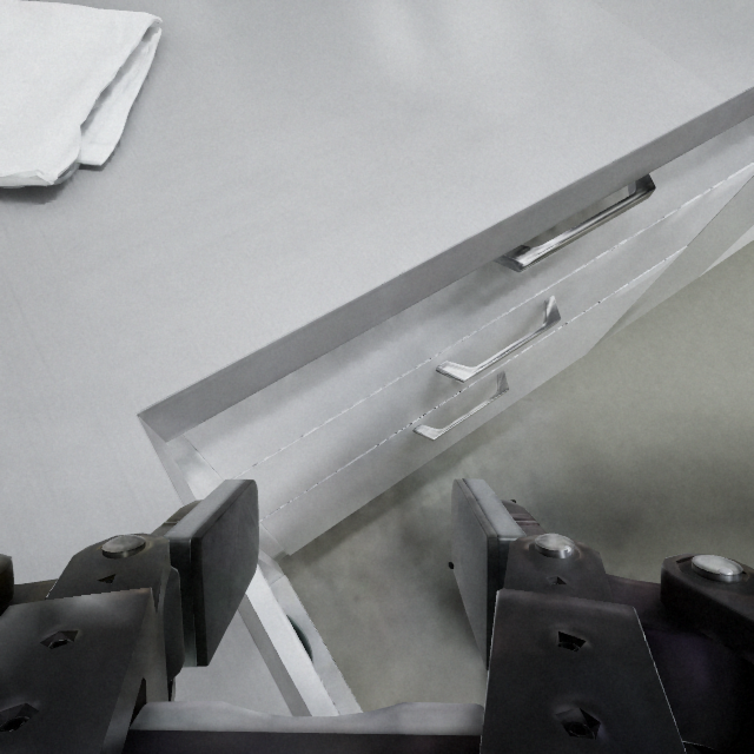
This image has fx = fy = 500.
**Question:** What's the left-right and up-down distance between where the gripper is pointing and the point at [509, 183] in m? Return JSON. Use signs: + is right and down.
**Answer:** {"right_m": 0.080, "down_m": -0.130}

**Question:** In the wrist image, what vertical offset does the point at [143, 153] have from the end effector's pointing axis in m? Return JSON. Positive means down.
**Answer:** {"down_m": -0.144}

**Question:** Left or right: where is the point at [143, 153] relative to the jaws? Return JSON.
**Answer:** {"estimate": "left"}

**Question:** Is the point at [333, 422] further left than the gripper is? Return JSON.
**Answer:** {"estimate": true}

